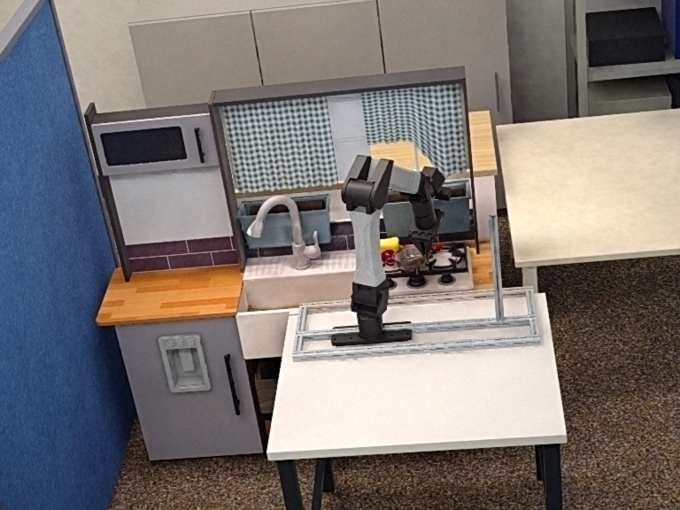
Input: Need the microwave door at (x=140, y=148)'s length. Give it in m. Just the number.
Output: 0.32
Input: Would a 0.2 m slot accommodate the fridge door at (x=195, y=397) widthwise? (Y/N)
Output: N.
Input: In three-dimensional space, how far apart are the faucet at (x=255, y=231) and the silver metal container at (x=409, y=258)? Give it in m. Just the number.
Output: 0.42
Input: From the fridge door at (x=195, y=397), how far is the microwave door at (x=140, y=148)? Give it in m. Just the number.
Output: 0.72
